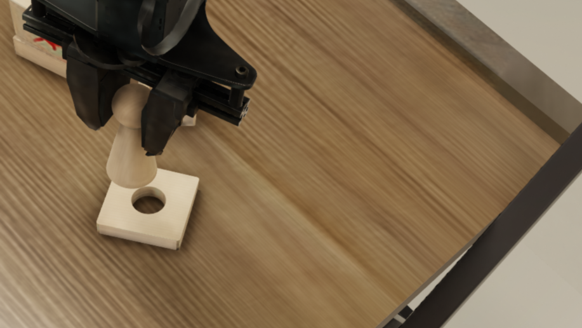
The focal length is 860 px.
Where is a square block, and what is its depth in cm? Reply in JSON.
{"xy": [155, 232], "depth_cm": 46.2}
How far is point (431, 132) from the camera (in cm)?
56.3
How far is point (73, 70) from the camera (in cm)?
36.4
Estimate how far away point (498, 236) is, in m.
0.539
